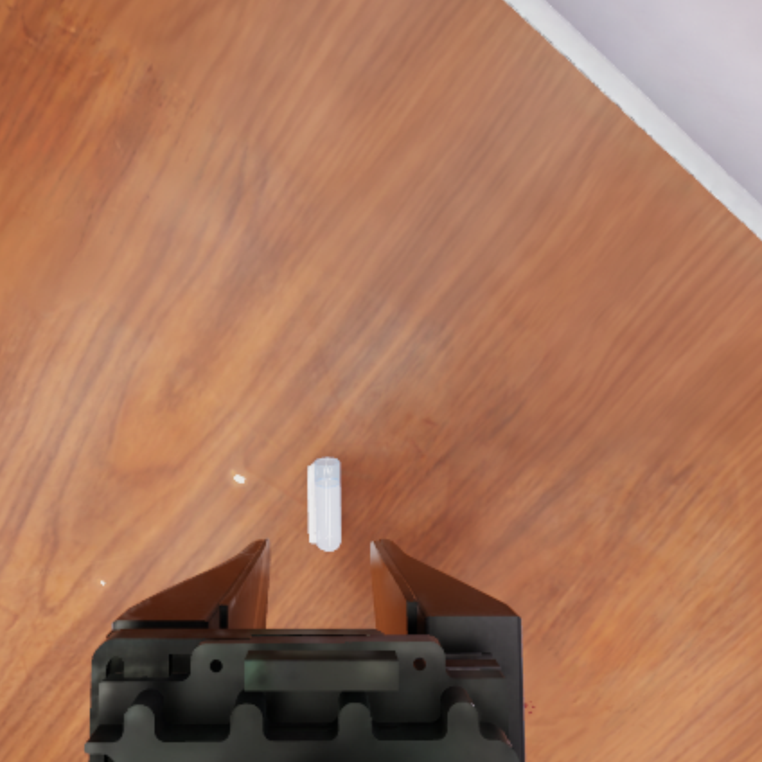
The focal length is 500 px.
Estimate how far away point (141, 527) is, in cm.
24.1
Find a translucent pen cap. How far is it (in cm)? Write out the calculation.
Pixel: (327, 477)
Opposite edges: (322, 458), (326, 551)
Apparent size = √((326 - 322)² + (551 - 458)²) = 93 px
Physical size ≈ 4.2 cm
Depth = focal length × physical size / apparent size = 500 × 4.2 / 93 = 22.6 cm
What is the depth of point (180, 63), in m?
0.199
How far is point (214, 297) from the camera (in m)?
0.218
